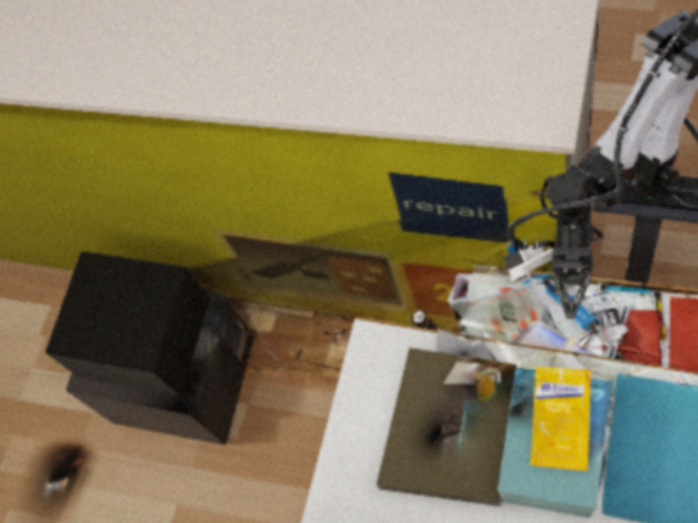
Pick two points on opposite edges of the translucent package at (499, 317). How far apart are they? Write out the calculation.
Physical size ≈ 16.3 cm
Edge pixels: (459, 328), (542, 306)
Size in pixels = sqrt((542 - 459)^2 + (328 - 306)^2) = 86 px
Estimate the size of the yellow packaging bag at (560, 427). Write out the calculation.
Physical size ≈ 16.9 cm
Edge pixels: (558, 468), (564, 368)
Size in pixels = sqrt((564 - 558)^2 + (468 - 368)^2) = 100 px
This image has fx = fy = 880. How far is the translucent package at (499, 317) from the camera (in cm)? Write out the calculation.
Distance from the camera = focal length * physical size / size in pixels = 880 * 16.3 / 86 = 166.8 cm
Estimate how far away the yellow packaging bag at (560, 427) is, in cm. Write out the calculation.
Distance from the camera = focal length * physical size / size in pixels = 880 * 16.9 / 100 = 148.7 cm
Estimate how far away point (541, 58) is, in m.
1.675
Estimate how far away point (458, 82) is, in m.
1.672
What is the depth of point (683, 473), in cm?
146.4
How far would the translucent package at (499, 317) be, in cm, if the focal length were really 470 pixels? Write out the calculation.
Distance from the camera = focal length * physical size / size in pixels = 470 * 16.3 / 86 = 89.1 cm
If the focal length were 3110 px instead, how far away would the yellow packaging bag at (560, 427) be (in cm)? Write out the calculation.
Distance from the camera = focal length * physical size / size in pixels = 3110 * 16.9 / 100 = 525.6 cm
